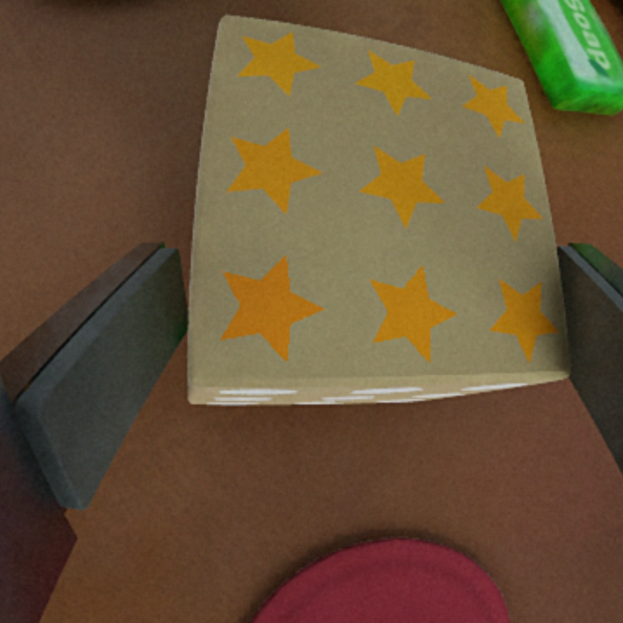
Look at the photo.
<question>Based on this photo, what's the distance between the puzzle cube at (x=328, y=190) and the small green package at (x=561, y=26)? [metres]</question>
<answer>0.187</answer>
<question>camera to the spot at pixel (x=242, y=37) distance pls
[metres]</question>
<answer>0.064</answer>
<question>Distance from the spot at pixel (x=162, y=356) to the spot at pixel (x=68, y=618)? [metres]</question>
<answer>0.094</answer>
